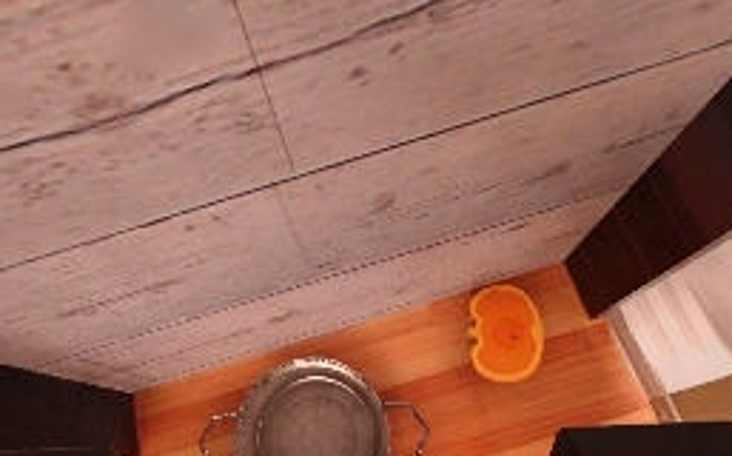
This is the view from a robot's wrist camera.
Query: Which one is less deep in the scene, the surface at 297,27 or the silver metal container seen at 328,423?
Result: the surface at 297,27
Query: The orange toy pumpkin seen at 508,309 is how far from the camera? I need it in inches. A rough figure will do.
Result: It's roughly 14 in from the lens.
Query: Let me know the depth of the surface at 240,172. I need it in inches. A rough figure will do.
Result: Roughly 6 in.
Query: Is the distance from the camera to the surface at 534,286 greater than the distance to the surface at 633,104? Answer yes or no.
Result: Yes.
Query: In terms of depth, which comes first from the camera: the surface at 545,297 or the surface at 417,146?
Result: The surface at 417,146 is closer.
